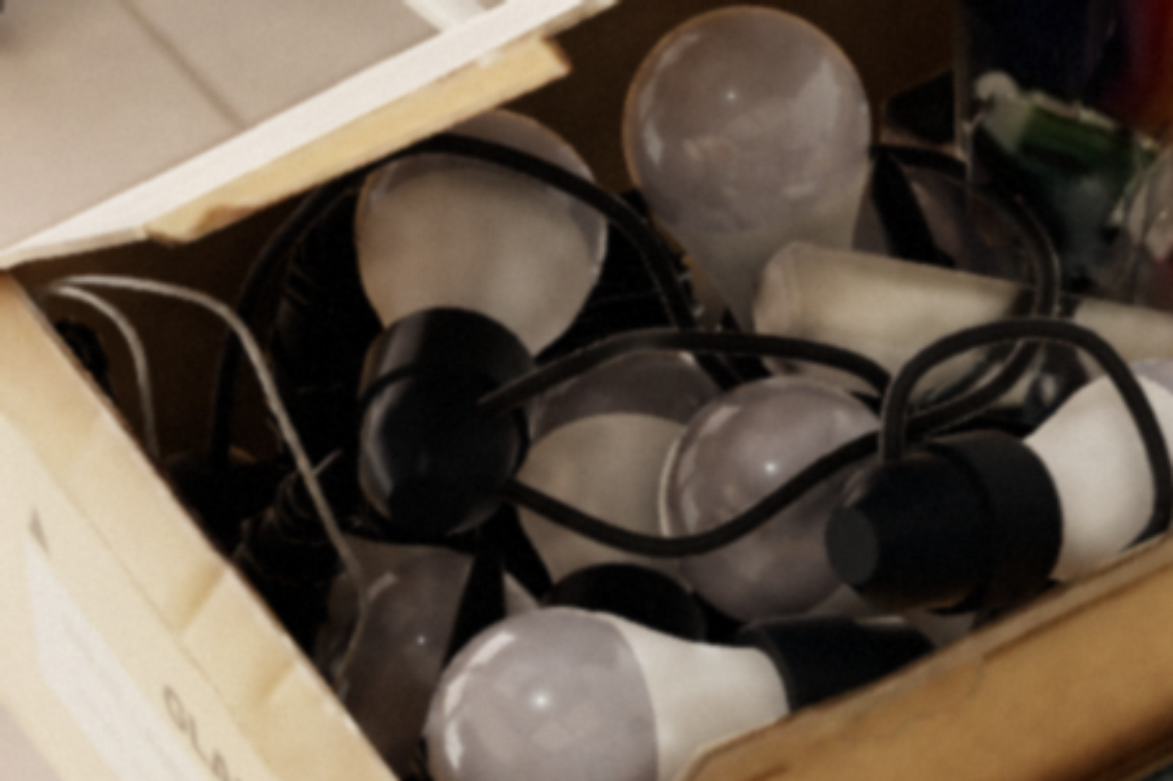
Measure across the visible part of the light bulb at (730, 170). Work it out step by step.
True span ≈ 5.8 cm
Edges: (654, 215), (865, 93)
Span in the image = √((865 - 654)² + (215 - 93)²) = 244 px
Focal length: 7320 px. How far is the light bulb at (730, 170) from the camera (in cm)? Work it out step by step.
Depth = focal length · true span / span in the image = 7320 · 5.8 / 244 = 174.0 cm
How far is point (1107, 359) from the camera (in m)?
1.691
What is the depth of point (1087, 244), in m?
1.785
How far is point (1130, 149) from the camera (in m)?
1.778
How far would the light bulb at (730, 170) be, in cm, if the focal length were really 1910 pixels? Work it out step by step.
Depth = focal length · true span / span in the image = 1910 · 5.8 / 244 = 45.4 cm
